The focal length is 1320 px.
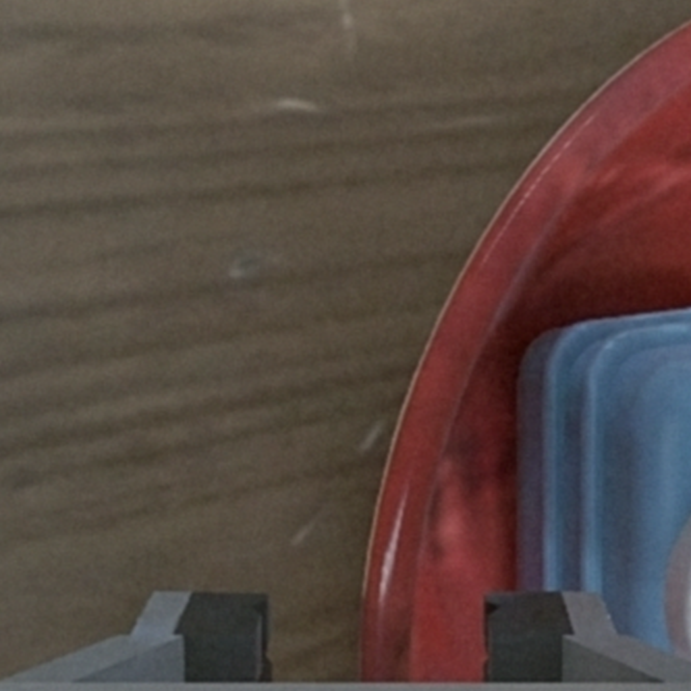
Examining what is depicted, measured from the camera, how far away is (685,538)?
18.8cm

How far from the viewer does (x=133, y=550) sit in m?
0.188

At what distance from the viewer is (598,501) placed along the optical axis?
0.196m

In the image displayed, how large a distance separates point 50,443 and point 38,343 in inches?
0.54

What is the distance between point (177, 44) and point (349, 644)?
3.78 inches

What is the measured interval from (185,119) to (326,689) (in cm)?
9.2

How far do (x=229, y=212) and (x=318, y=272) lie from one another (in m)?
0.017

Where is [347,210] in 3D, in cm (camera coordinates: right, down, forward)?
(0.0, -2.0, 19.7)

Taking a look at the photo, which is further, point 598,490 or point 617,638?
point 598,490

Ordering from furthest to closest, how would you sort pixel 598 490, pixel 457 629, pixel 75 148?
1. pixel 457 629
2. pixel 598 490
3. pixel 75 148

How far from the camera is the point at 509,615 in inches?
6.17

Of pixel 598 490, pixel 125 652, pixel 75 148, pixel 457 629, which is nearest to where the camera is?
pixel 125 652

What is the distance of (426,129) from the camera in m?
0.202

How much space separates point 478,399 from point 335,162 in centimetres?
4.6

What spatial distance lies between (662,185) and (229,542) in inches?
3.53

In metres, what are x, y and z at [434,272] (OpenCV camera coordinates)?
(0.014, -0.011, 0.207)

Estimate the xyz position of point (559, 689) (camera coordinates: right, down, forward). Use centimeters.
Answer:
(1.9, 3.0, 11.5)

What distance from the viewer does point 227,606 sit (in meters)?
0.161

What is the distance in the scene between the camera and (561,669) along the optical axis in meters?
0.151

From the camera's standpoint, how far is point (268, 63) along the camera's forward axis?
0.187 metres

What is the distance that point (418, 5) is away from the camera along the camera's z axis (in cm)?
19.8

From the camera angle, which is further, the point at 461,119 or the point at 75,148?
the point at 461,119

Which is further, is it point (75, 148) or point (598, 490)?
point (598, 490)
